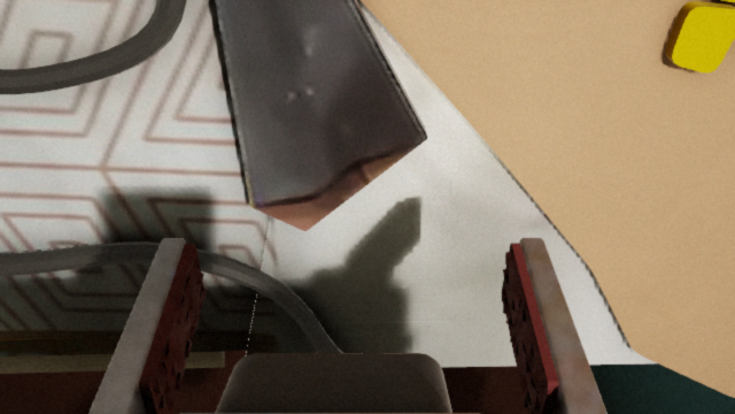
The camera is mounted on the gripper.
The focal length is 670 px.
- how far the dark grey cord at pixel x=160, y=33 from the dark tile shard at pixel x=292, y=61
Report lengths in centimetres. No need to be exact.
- 3 cm
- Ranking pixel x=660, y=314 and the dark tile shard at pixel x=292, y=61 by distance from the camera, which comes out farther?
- pixel x=660, y=314
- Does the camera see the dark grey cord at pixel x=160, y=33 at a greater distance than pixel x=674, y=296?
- nope
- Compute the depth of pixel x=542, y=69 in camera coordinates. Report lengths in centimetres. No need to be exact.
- 19 cm
